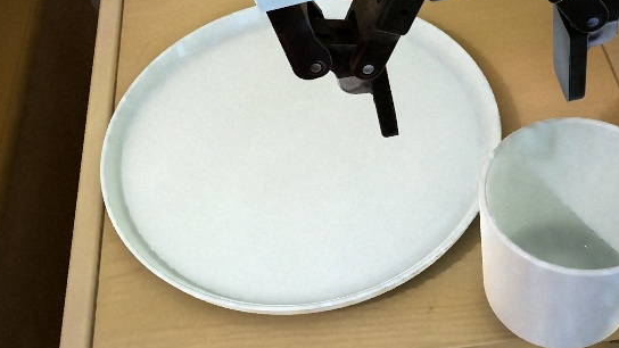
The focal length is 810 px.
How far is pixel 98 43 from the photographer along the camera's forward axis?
25.20 inches

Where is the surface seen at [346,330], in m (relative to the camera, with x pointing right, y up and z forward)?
(0.021, -0.090, 0.467)

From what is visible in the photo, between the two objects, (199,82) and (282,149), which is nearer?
(282,149)

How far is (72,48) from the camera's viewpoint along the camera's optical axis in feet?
2.714

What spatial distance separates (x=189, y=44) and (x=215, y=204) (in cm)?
14.6

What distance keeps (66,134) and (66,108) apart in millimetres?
28

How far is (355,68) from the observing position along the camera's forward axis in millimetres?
291

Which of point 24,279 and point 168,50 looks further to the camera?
point 24,279

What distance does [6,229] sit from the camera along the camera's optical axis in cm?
61.7

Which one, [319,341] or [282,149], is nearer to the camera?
[319,341]

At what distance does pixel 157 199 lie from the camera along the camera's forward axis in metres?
0.529

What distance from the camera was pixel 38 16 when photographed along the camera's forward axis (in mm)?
751

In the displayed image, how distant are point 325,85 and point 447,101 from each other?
0.086 metres

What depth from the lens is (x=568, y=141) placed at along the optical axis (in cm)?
42.0

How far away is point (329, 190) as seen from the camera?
516mm

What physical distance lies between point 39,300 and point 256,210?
248 mm

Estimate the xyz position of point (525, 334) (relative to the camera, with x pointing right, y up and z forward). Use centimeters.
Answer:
(11.5, -8.6, 43.0)
